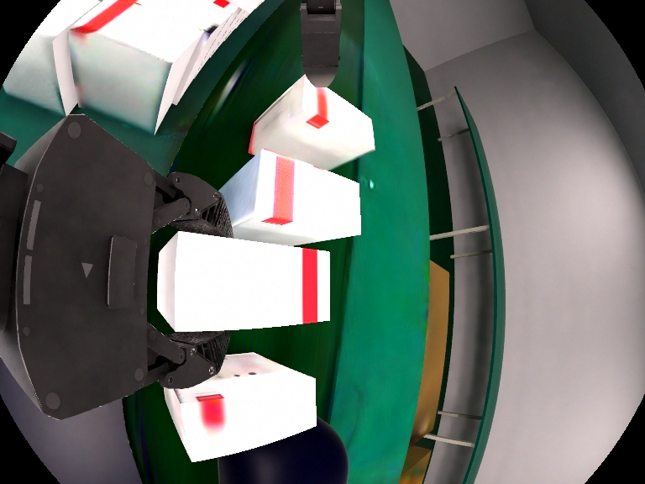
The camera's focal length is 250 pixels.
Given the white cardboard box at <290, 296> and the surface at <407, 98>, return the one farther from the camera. The surface at <407, 98>.
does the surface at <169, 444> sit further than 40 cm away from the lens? No.
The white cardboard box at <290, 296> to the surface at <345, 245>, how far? 28.8 cm.
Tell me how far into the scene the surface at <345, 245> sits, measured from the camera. 46.2 cm.
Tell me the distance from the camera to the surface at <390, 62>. 86.7 cm.
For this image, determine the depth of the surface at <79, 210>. 4.1 cm.
